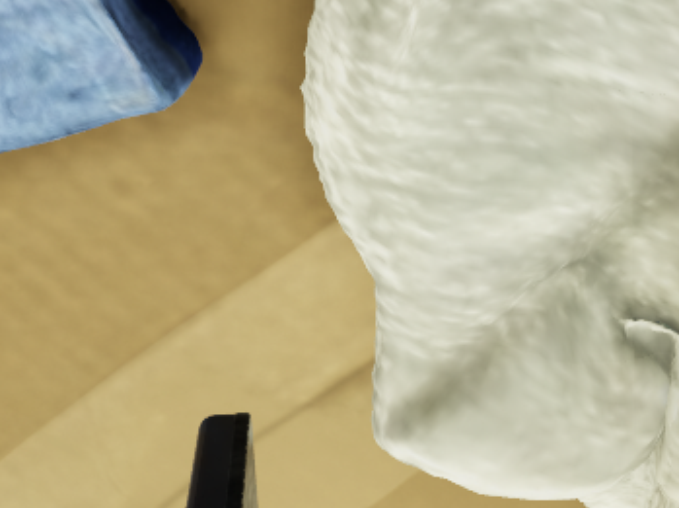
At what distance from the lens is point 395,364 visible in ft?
0.780

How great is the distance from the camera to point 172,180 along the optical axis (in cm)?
26.5

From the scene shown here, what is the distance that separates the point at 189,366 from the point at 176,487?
36mm

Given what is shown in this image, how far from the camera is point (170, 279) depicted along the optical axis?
277mm

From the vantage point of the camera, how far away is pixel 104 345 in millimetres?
285

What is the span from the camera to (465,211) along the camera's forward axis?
0.737ft

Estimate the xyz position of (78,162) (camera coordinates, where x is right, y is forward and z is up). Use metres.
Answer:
(-0.053, 0.262, 0.018)

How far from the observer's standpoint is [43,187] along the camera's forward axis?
26.5cm

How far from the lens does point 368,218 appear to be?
0.762 feet

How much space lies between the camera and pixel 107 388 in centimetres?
29.1

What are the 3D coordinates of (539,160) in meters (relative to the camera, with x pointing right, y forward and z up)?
(0.035, 0.222, 0.016)

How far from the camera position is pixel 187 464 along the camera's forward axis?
0.994ft

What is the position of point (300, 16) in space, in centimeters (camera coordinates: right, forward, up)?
(-0.7, 24.8, 4.5)
